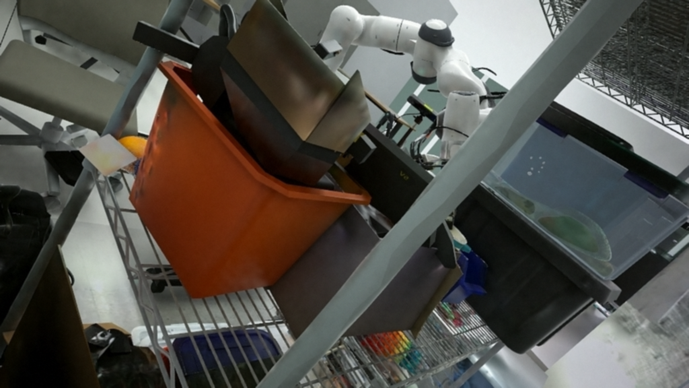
closer to viewer the orange basket at (x=261, y=225) vs the brown open box at (x=279, y=44): the brown open box
3D dist the dark lid at (x=564, y=121) to the orange basket at (x=261, y=225): 37 in
3D distance between the spot at pixel (x=434, y=217) and the brown open box at (x=279, y=44): 9 in
the dark lid at (x=564, y=121) depth (from camera): 41 in
the spot at pixel (x=482, y=160) camera range: 10 in
the spot at pixel (x=133, y=17) camera range: 65 in
est. distance the spot at pixel (x=113, y=313) to the spot at pixel (x=360, y=29): 50 in
